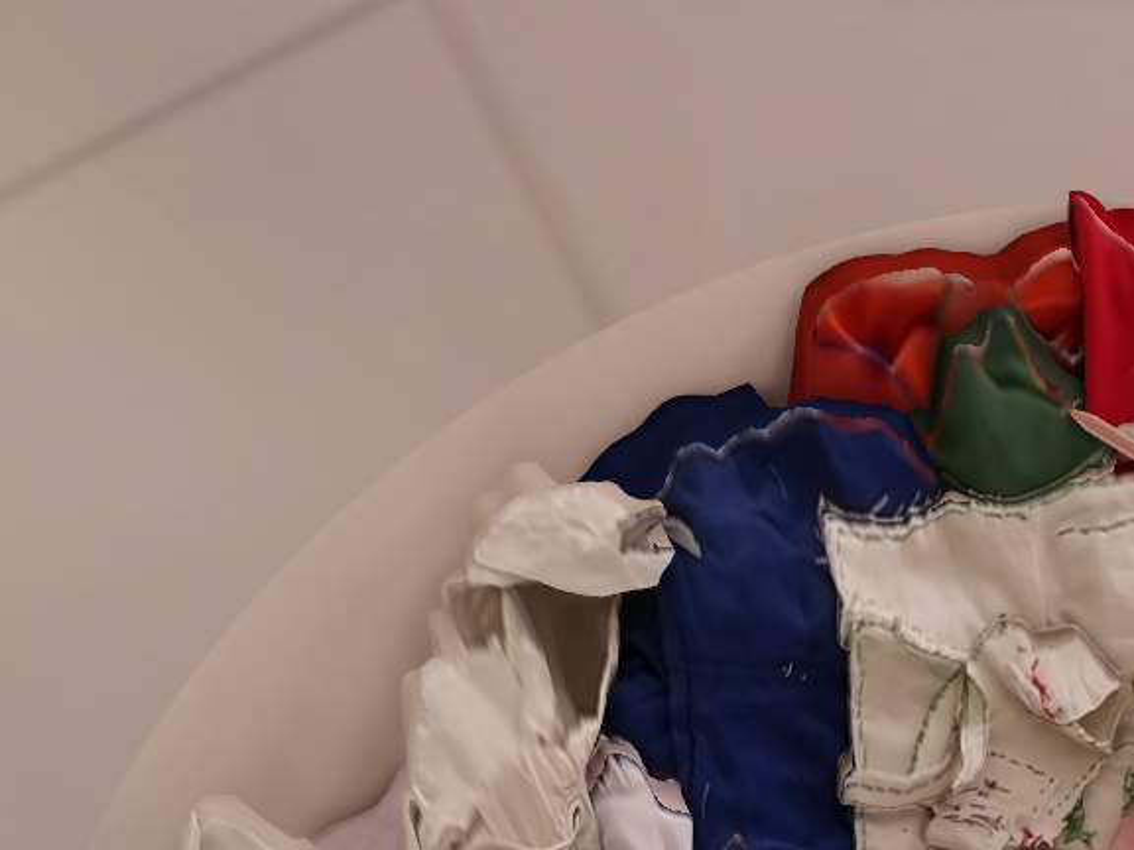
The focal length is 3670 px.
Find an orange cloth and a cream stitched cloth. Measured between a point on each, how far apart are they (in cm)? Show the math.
Orange cloth: pixel (859, 355), depth ≈ 158.8 cm
Cream stitched cloth: pixel (1018, 766), depth ≈ 154.8 cm
Offset in the image plane ≈ 18.6 cm
Depth offset = 158.8 − 154.8 = 4.0 cm
Total distance = √(offset in the image plane² + depth offset²) = √(18.6² + 4.0²) = 19.0 cm
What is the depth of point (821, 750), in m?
1.538
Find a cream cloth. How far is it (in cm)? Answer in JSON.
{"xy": [536, 622], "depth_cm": 152.9}
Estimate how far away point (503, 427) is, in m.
1.643
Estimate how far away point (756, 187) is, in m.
2.312
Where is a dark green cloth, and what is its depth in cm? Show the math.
Pixel: (981, 370)
Edge pixels: (962, 328), (1040, 493)
Apparent size = √((1040 − 962)² + (493 − 328)²) = 183 px
Real size ≈ 8.2 cm
Depth = focal length × real size ÷ apparent size = 3670 × 8.2 ÷ 183 = 164.4 cm
